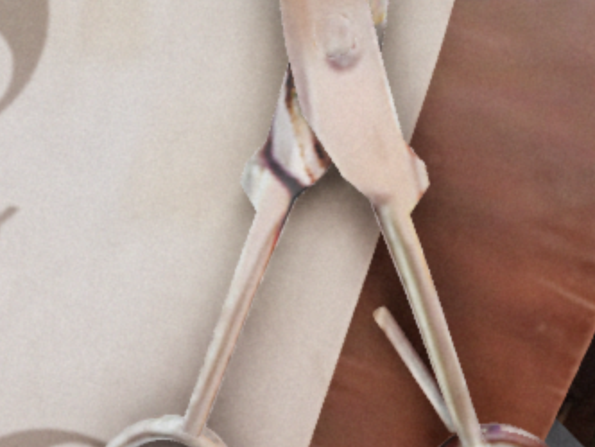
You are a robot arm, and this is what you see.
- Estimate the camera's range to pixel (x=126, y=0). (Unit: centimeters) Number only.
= 8.9
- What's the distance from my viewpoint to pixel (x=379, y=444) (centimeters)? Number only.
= 9.2
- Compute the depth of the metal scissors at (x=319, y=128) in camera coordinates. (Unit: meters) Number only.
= 0.081
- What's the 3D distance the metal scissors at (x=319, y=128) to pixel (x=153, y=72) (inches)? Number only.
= 1.2
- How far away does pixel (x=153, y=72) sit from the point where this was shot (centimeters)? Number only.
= 8.9
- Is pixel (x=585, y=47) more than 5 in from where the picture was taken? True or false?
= false
